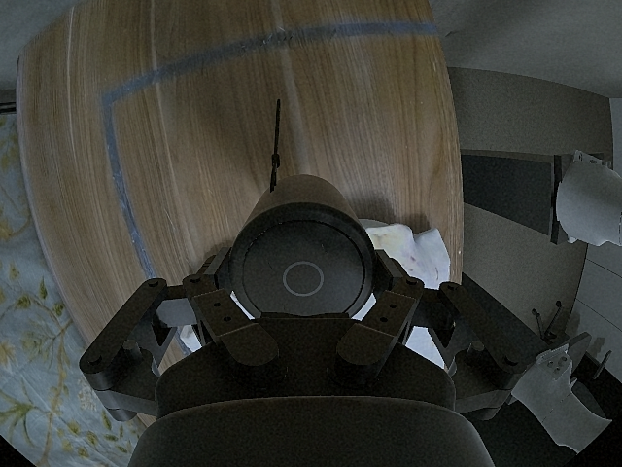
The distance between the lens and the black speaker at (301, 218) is 0.12 m.
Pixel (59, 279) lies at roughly 0.35 m from the camera.
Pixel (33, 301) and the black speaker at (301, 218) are 0.55 m apart.
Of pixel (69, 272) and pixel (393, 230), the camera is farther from pixel (69, 272).
